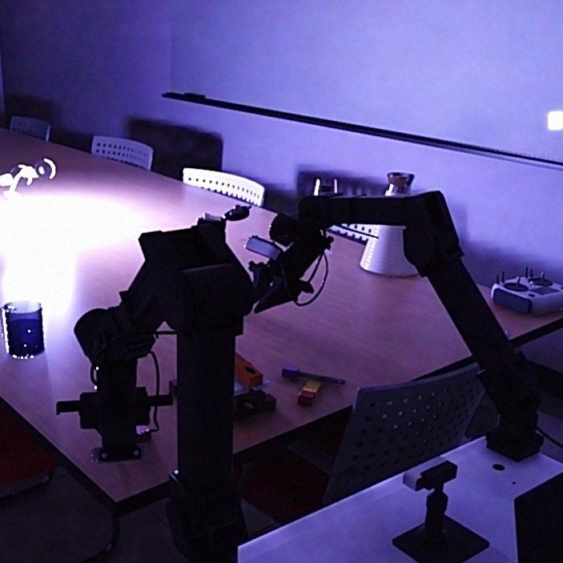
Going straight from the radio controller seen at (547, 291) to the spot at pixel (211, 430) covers 1.34 m.
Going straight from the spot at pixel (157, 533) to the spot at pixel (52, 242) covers 0.93 m.
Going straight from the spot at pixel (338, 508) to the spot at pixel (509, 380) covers 0.35 m.
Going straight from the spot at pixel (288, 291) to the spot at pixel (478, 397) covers 0.51 m.
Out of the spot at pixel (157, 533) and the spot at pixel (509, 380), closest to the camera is the spot at pixel (509, 380).
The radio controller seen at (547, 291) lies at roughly 1.92 m from the camera.
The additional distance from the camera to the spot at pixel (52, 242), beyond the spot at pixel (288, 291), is 0.85 m.
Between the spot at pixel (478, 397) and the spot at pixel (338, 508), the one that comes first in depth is the spot at pixel (338, 508).
